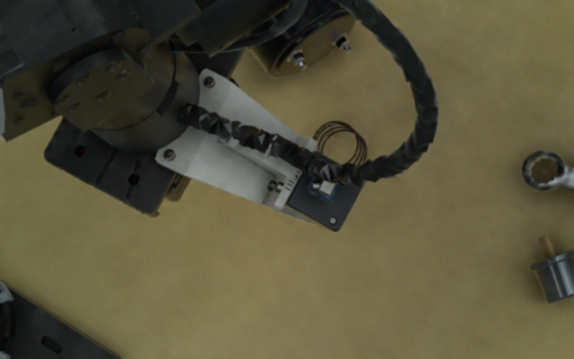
Hey, which is nearer the camera, the spot at (404, 39) or the coil spring at (346, 126)? the spot at (404, 39)
what is distance of the dark grey flanged cylinder at (560, 277) to the camera
In cm, please. 82.1 cm
does the spot at (105, 124) sit further than 100 cm away from the lens
(Y/N) N
What's the spatial distance between the coil spring at (346, 126) and the spot at (532, 131)? In cm, please. 10.6 cm
